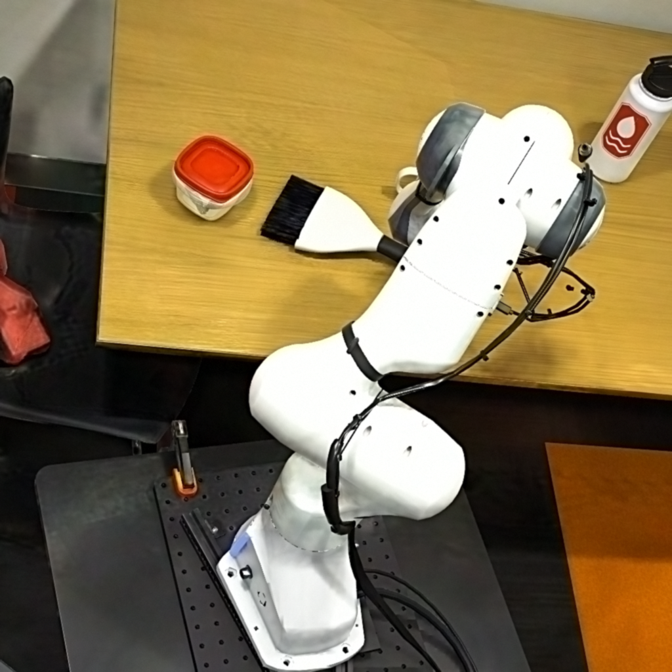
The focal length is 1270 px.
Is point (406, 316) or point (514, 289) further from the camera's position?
point (514, 289)

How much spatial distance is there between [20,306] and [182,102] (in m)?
0.45

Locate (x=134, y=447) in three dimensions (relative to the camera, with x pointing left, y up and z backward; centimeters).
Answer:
(33.6, -18.5, -211.6)

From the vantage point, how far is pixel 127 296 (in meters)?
1.94

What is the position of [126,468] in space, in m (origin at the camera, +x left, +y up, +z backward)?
(0.283, -0.179, -1.715)

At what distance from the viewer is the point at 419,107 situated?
2347 millimetres

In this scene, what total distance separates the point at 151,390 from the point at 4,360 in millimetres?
248

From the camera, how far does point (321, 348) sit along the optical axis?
1.37 meters

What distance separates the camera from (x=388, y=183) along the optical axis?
221.9 cm

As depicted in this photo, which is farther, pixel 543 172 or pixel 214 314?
pixel 214 314

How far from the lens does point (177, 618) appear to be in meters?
1.61

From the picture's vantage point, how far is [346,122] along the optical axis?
2.27 meters

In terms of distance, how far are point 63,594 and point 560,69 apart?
1.48 metres

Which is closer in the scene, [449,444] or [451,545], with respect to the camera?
[449,444]

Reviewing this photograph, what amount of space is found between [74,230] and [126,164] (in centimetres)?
27.2

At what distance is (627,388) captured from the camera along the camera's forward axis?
209.8 cm

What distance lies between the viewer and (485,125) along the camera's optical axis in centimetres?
137.8
